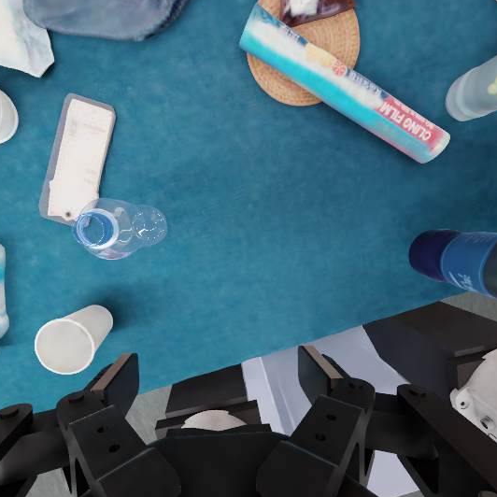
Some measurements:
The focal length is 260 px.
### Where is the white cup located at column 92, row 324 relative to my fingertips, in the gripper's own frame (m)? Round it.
0.16 metres left, 0.04 metres down and 0.20 metres forward

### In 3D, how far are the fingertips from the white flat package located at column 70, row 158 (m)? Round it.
about 0.36 metres

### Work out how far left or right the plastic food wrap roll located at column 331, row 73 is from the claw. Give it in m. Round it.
0.14 metres right

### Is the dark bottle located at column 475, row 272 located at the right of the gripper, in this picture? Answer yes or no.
yes

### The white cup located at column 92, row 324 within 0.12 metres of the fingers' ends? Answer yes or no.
no

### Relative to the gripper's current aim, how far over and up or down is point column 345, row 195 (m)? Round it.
0.19 metres right and 0.14 metres up

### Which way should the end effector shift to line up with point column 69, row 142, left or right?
left

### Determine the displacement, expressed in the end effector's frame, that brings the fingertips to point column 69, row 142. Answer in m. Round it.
0.20 metres left, 0.21 metres up and 0.23 metres forward

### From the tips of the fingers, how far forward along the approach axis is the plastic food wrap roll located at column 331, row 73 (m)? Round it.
about 0.19 metres

